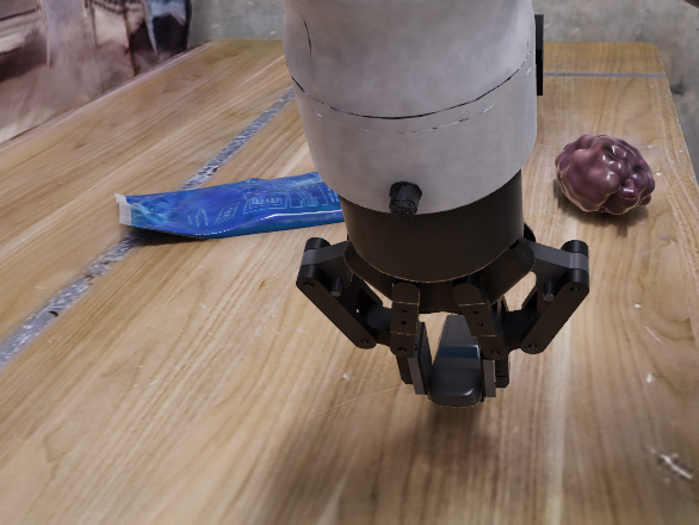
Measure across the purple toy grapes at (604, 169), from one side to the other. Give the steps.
Real span ~ 6.4 cm
Opposite edges: (602, 212), (607, 136)
Span in pixels = sqrt((607 - 602)**2 + (212 - 136)**2) = 76 px
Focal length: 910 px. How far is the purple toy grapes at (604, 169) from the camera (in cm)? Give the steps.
Depth = focal length * real span / span in pixels = 910 * 6.4 / 76 = 76.6 cm
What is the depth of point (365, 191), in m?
0.321
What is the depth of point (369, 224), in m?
0.347
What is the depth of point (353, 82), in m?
0.286
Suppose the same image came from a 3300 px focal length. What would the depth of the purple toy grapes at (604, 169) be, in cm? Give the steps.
Depth = focal length * real span / span in pixels = 3300 * 6.4 / 76 = 277.9 cm
